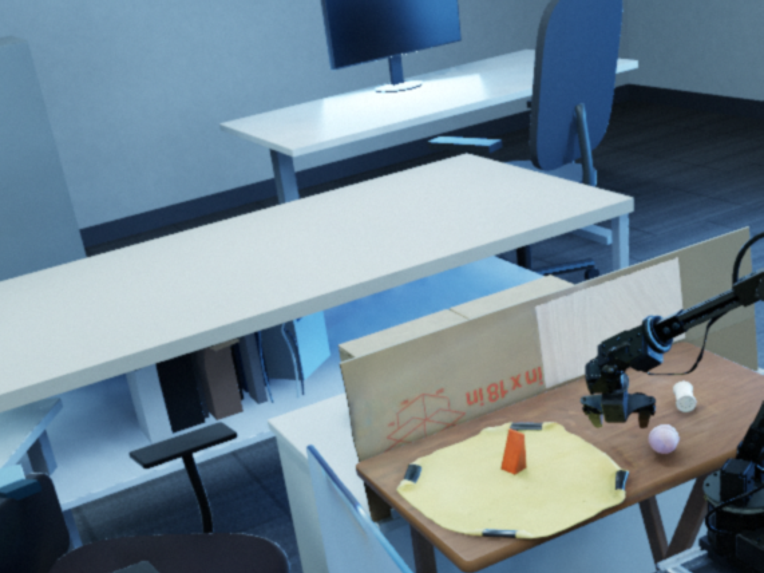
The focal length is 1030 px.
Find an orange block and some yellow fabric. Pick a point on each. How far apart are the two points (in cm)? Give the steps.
Orange block: at (517, 441), depth: about 151.1 cm
Yellow fabric: at (476, 485), depth: about 150.8 cm
Gap in the image plane: about 8.8 cm
Depth gap = 151.1 - 150.8 = 0.3 cm
Total distance = sqrt(gap in the image plane^2 + depth gap^2) = sqrt(8.8^2 + 0.3^2) = 8.8 cm
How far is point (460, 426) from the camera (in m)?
1.677
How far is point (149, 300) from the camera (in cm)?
234.0
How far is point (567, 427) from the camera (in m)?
1.621
